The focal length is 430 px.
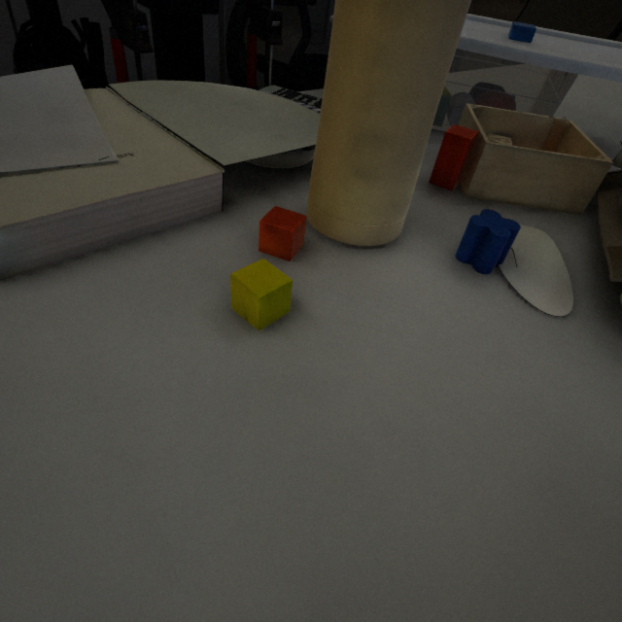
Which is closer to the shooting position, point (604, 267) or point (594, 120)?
point (604, 267)

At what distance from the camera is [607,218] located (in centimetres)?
41.0

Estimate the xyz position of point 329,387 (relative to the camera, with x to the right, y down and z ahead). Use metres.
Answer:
(0.012, 0.047, 0.269)

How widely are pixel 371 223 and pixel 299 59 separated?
4.624 feet

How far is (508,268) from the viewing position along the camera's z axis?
38.4cm

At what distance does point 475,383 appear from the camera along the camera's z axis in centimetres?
28.5

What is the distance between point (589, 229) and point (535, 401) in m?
0.277

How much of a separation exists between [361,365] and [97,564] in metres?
0.174

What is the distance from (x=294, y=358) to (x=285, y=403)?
0.036 meters

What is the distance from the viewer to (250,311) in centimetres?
29.2

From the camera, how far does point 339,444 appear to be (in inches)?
9.47

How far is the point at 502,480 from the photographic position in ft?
0.773

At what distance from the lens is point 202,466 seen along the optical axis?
0.223 m

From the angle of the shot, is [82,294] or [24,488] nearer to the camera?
[24,488]

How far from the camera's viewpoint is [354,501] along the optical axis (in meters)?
0.218

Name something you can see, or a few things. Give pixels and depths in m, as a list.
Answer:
- red block (288, 227): 0.341 m
- white oval disc (548, 272): 0.383 m
- yellow block (250, 288): 0.281 m
- blue block (477, 241): 0.369 m
- white paper (57, 121): 0.405 m
- cream open book (120, 201): 0.330 m

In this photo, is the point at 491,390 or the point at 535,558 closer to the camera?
the point at 535,558

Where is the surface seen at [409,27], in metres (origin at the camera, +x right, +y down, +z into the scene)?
(0.062, -0.177, 0.272)
